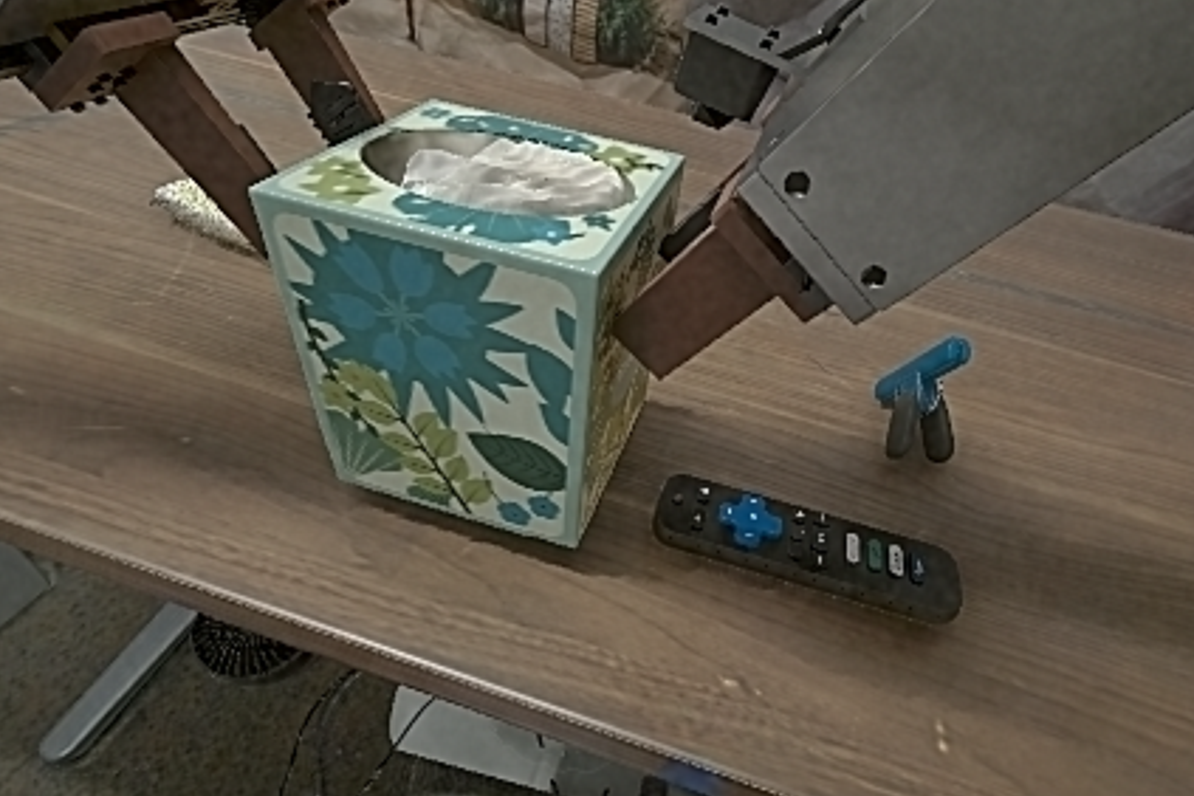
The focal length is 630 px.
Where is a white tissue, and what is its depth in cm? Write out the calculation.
Location: (560, 190)
Endpoints: (406, 167), (623, 187)
Size in pixels = √((623 - 406)² + (187 - 167)²) = 218 px
True size ≈ 7.9 cm
Distance from the camera = focal length × true size / size in pixels = 630 × 7.9 / 218 = 22.8 cm
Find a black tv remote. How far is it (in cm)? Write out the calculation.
Location: (828, 563)
Endpoints: (655, 503), (961, 593)
Size in pixels = √((961 - 655)² + (593 - 503)²) = 319 px
True size ≈ 14.0 cm
Distance from the camera = focal length × true size / size in pixels = 630 × 14.0 / 319 = 27.6 cm
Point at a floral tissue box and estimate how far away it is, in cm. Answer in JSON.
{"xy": [498, 419], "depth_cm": 22.7}
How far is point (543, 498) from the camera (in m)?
0.25
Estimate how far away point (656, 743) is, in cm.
23.1
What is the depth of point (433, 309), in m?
0.20
